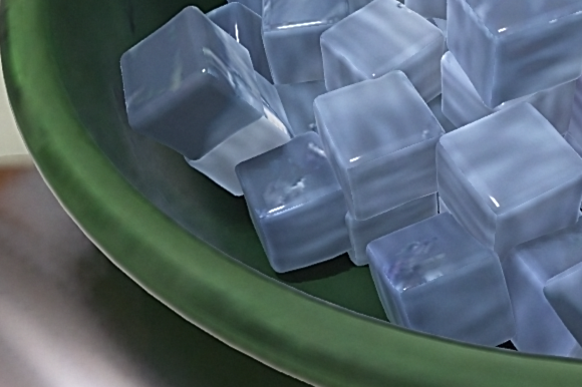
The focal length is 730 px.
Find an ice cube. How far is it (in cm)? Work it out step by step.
Position in the image: (202, 64)
Edges: (149, 35), (226, 139)
Span in the image = √((226 − 149)² + (139 − 35)²) = 129 px
Actual span ≈ 2.3 cm
Depth = focal length × actual span / span in the image = 730 × 2.3 / 129 = 13.0 cm
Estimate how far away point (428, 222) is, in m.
0.130
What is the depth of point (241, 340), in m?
0.074
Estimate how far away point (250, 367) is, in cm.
11.3
